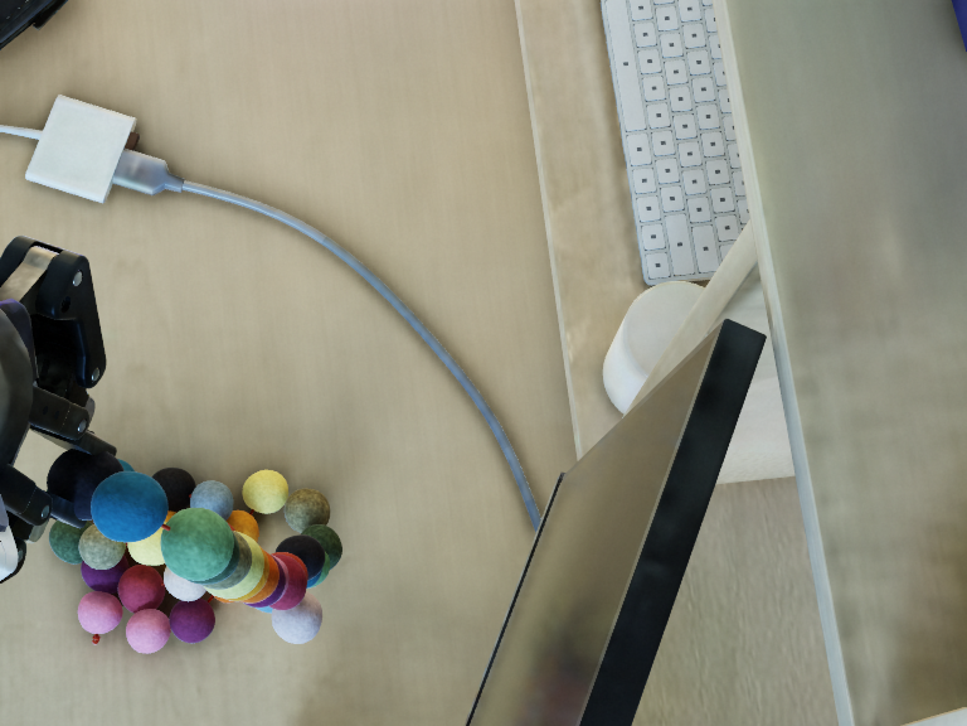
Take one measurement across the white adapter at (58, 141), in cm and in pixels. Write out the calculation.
True size ≈ 7.5 cm
Endpoints: (8, 126), (119, 160)
Apparent size = √((119 − 8)² + (160 − 126)²) = 116 px
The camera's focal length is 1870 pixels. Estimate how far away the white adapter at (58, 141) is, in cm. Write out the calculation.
Depth = focal length × true size / apparent size = 1870 × 7.5 / 116 = 120.9 cm
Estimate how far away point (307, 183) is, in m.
1.190
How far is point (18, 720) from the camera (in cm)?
108.9
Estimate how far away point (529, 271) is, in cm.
118.4
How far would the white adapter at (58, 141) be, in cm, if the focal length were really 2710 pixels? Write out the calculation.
Depth = focal length × true size / apparent size = 2710 × 7.5 / 116 = 175.2 cm
